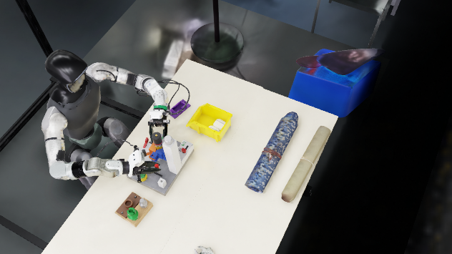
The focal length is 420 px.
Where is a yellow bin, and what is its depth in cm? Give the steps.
Pixel: (202, 125)
Opposite edges: (193, 113), (227, 129)
Apparent span = √((227 - 193)² + (129 - 113)²) = 38 px
Physical span ≈ 17.2 cm
Distance = focal length × physical span / apparent span = 420 × 17.2 / 38 = 190.1 cm
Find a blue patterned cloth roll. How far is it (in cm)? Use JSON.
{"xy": [267, 164], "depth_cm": 176.0}
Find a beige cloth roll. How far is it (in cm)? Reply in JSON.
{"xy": [295, 177], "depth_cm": 173.0}
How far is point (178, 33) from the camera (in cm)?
321.4
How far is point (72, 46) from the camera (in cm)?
317.0
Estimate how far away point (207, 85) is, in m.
2.022
